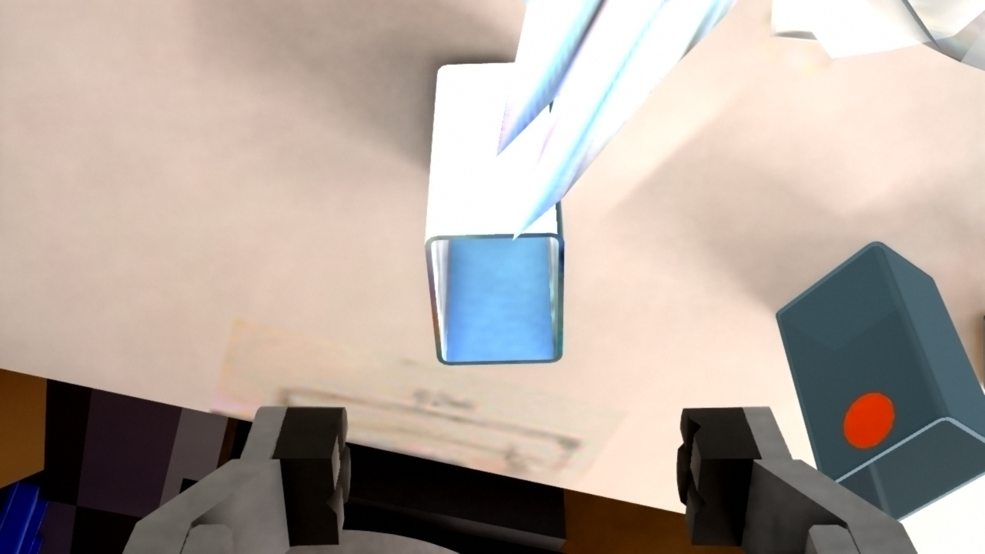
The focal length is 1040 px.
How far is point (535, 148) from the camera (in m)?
0.243
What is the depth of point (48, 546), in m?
1.639
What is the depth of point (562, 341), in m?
0.245
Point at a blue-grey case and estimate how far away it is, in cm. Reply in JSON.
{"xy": [893, 335], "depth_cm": 28.9}
